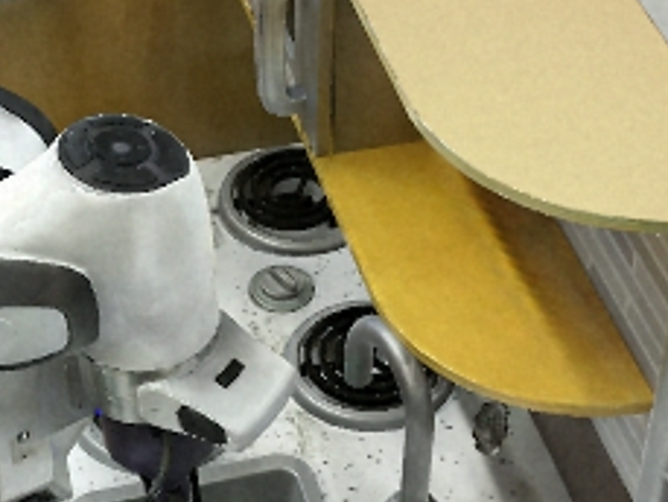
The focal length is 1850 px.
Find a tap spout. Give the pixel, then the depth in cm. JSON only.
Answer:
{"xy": [415, 488], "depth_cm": 121.0}

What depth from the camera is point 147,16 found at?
1.502 m

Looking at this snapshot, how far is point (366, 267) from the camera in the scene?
1152 mm

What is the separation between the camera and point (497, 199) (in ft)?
3.947

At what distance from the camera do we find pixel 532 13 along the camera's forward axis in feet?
3.446

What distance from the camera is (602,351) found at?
3.614 feet

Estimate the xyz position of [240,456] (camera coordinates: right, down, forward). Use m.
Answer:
(-0.069, 0.152, 1.359)

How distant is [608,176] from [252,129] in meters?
0.700

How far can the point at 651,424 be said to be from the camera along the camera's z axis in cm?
106.9

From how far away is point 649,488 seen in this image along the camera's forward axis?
1096mm

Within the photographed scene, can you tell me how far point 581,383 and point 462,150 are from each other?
0.640ft

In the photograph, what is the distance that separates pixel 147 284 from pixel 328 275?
51.4 cm

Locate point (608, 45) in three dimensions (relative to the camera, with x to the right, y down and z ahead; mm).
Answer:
(150, -113, 1029)

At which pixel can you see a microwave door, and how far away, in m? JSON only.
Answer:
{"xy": [293, 4], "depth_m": 1.252}

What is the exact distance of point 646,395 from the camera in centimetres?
107.6
